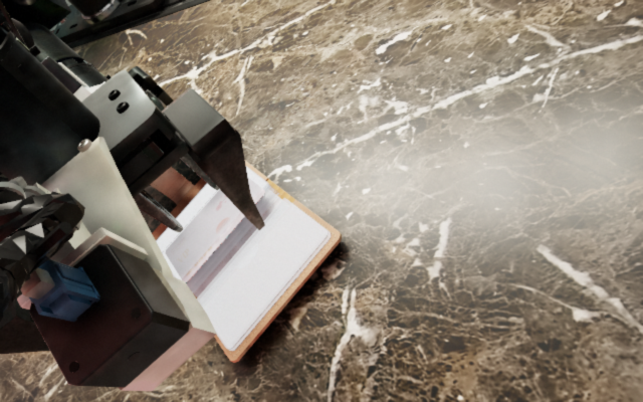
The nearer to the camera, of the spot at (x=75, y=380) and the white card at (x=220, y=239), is the spot at (x=75, y=380).
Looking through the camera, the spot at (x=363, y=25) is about 17.4 in away.
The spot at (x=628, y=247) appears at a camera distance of 10.3 in.
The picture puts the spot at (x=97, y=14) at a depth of 25.8 in.
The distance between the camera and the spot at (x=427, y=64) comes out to 15.2 in.
